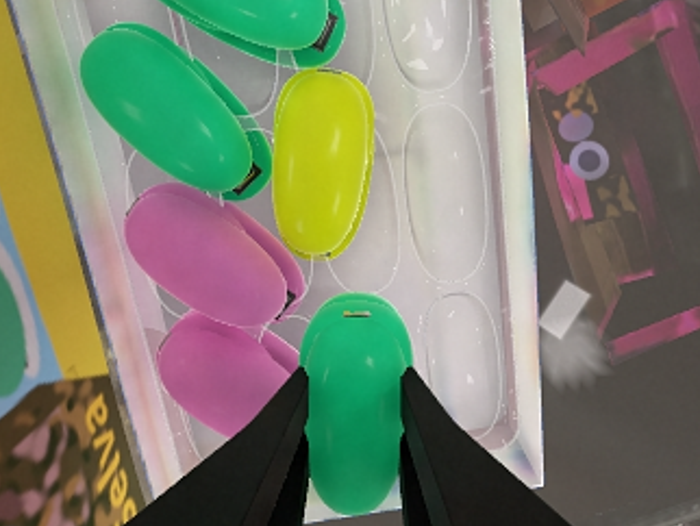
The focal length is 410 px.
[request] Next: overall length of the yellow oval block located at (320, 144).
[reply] around 0.053 meters
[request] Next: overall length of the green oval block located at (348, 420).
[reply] around 0.054 meters
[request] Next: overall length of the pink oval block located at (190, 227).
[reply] around 0.052 meters
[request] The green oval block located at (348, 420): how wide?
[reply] around 0.021 meters
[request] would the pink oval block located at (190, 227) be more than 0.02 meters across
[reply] yes
